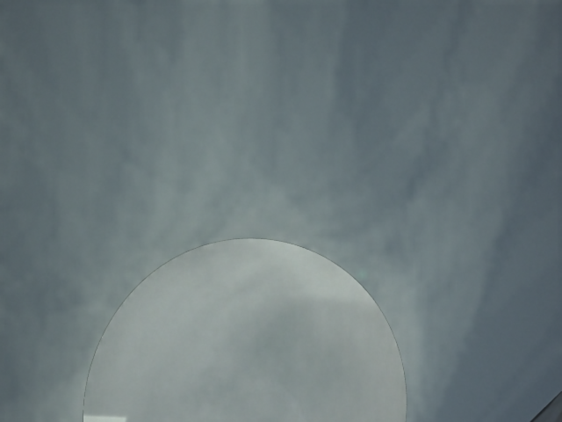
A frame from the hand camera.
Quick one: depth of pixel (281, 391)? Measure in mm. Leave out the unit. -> 143
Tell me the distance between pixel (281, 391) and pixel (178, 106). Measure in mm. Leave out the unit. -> 110
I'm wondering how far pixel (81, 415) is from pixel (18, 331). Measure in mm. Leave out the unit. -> 41
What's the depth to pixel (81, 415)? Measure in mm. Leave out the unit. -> 97
